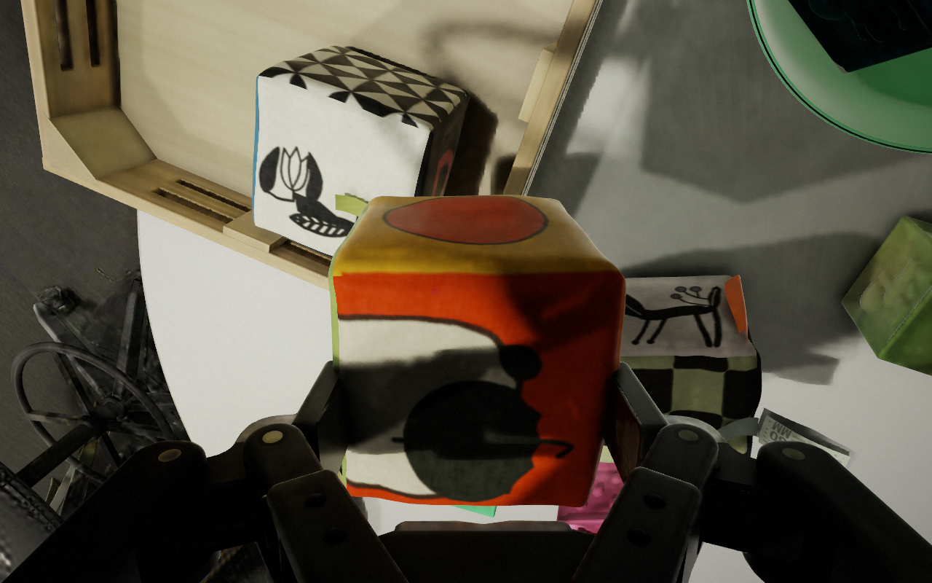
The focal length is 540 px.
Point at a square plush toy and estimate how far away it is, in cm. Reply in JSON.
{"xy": [508, 369], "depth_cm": 14.1}
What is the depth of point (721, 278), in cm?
29.3
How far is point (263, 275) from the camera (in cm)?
39.8
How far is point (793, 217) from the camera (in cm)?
28.2
